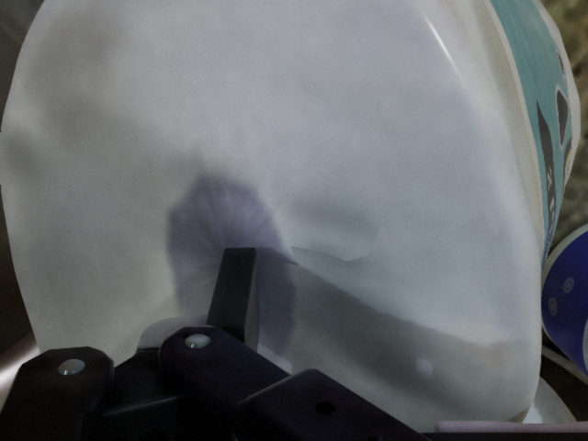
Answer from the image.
Guess how far the spot at <383, 56> is from the lens. Roughly is fine. Answer: 14 centimeters
The spot at <25, 327> — depth? Roughly is fine. Answer: 38 centimeters
How far away from the viewer does the spot at <179, 141> sit? Roughly is fine. Answer: 16 centimeters
How far does the spot at <72, 163> lie from the point of view of this shot? Roughly is fine. Answer: 17 centimeters
The spot at <383, 56> to the spot at <72, 163>, how far? Roughly is fine. Answer: 8 centimeters
How distant is the spot at <492, 186> from the spot at <179, 141>? Roughly is fine. Answer: 7 centimeters
